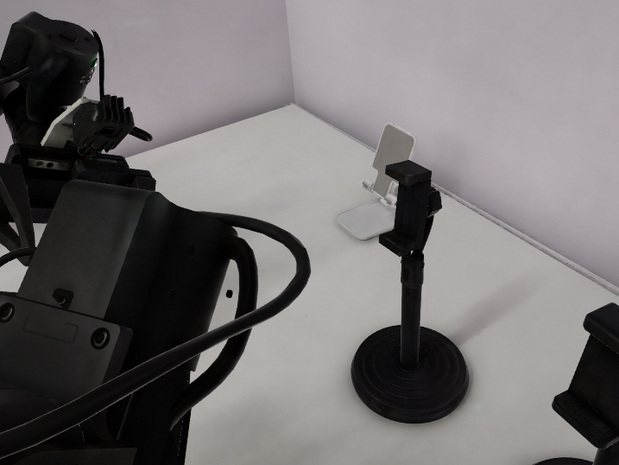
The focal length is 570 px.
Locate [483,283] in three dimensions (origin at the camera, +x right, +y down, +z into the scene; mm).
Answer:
(203, 60, 663)

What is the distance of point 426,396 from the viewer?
521 mm

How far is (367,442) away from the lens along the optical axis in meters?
0.507

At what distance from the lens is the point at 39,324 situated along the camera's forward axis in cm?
17.7

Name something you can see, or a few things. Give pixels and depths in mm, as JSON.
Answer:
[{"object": "black phone stand", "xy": [404, 355], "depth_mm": 538}]

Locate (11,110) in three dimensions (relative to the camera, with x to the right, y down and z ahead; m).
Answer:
(-0.280, -0.115, 0.528)

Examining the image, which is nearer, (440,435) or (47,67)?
(47,67)

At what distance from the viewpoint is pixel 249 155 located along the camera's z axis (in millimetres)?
968

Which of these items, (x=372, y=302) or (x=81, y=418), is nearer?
(x=81, y=418)

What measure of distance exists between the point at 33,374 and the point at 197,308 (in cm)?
5.7

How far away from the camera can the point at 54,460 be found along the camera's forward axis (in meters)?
0.131

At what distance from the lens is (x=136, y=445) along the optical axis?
0.187 metres

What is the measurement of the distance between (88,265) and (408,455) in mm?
396

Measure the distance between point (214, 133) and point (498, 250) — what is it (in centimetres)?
57.2

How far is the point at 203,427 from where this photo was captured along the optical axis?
0.533 metres

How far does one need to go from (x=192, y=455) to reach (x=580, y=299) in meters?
0.441

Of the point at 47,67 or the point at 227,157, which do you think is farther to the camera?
the point at 227,157

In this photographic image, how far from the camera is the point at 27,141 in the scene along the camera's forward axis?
0.503 m
